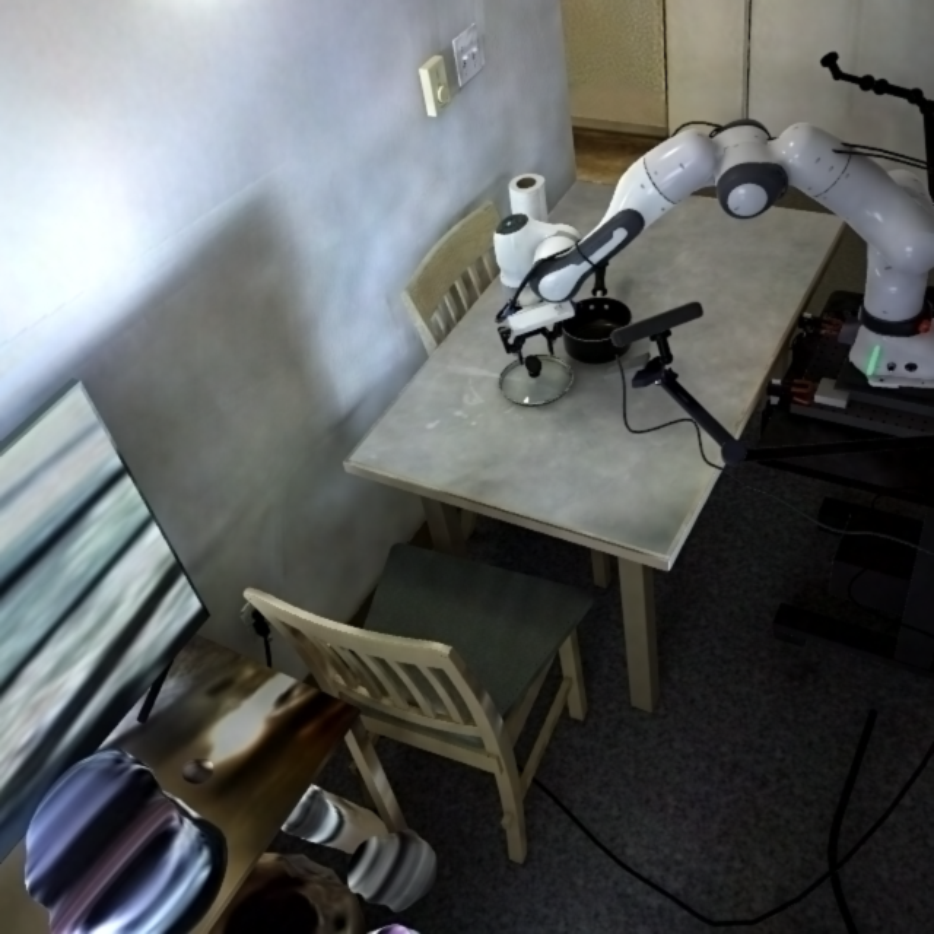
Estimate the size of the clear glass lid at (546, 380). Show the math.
Physical size ≈ 17.0 cm
Edge pixels: (499, 380), (573, 380)
Apparent size = 573 − 499 = 74 px
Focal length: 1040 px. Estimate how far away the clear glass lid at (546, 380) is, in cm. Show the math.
Distance = focal length × physical size / apparent size = 1040 × 17.0 / 74 = 238.9 cm
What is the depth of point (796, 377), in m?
2.263
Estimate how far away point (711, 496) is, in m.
3.050
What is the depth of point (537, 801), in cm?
246.9
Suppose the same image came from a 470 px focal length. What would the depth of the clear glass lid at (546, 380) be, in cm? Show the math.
Distance = focal length × physical size / apparent size = 470 × 17.0 / 74 = 108.0 cm
